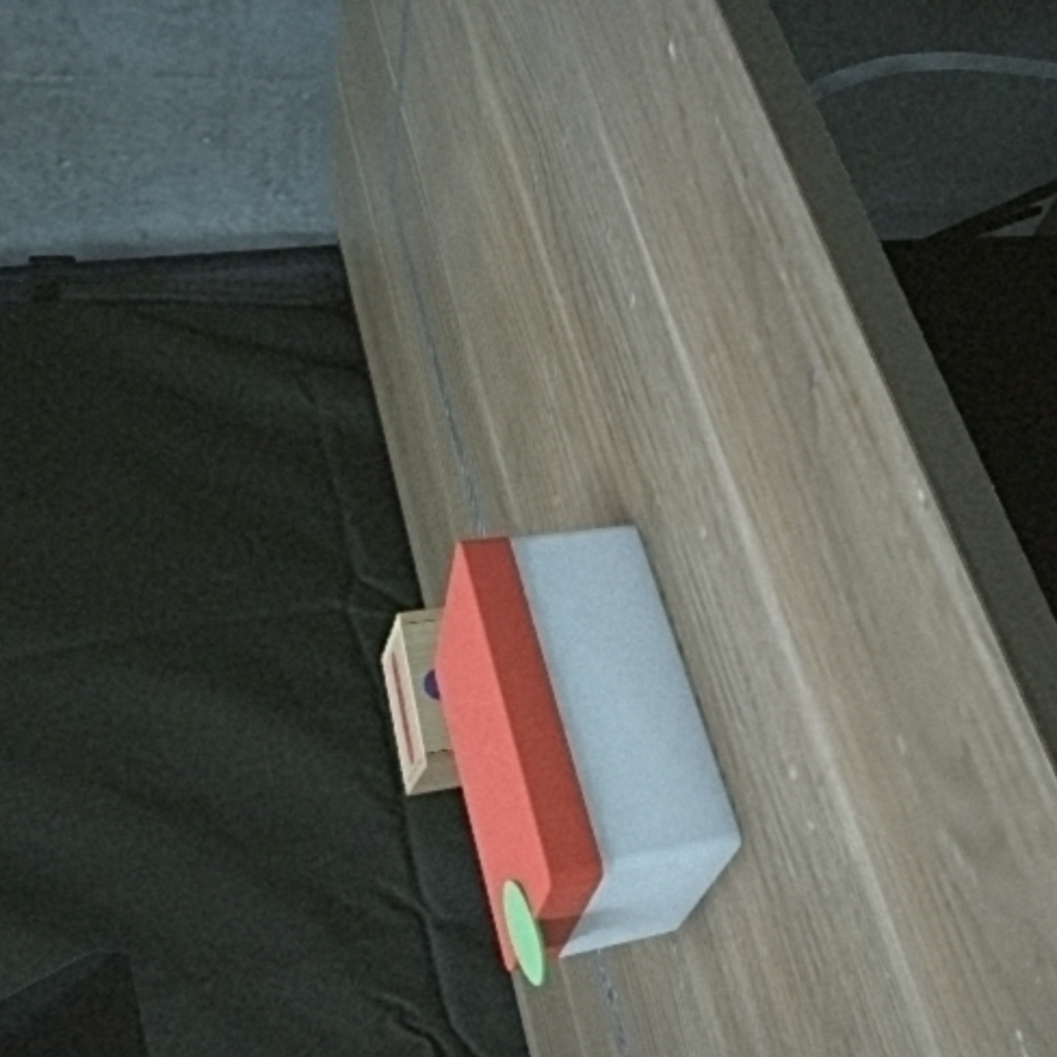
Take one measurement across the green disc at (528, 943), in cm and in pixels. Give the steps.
Actual span ≈ 4.3 cm
Endpoints: (508, 882), (542, 983)
Span in pixels = √((542 − 508)² + (983 − 882)²) = 107 px
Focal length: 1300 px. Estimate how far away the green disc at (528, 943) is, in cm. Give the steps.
Distance from the camera = focal length × actual span ÷ span in pixels = 1300 × 4.3 ÷ 107 = 52.2 cm
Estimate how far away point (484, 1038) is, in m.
0.953
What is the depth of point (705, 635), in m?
0.524
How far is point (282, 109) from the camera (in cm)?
118.0
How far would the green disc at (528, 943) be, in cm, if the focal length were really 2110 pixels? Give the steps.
Distance from the camera = focal length × actual span ÷ span in pixels = 2110 × 4.3 ÷ 107 = 84.8 cm
